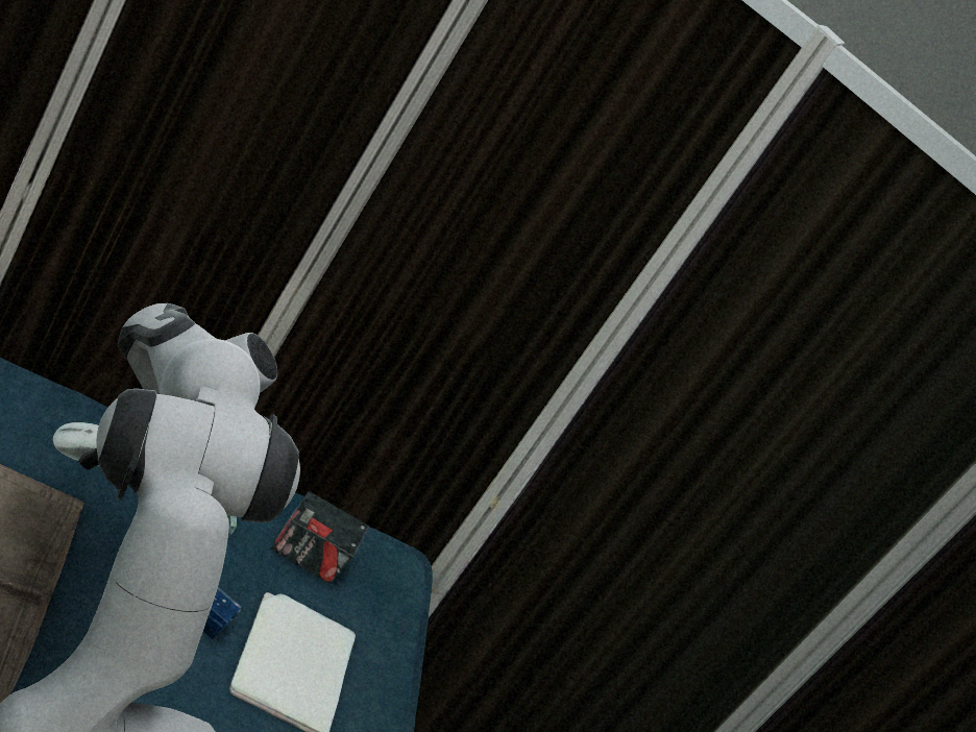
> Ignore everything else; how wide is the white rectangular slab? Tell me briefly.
It measures about 16 cm.
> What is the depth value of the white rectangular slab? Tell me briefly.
Around 237 cm.
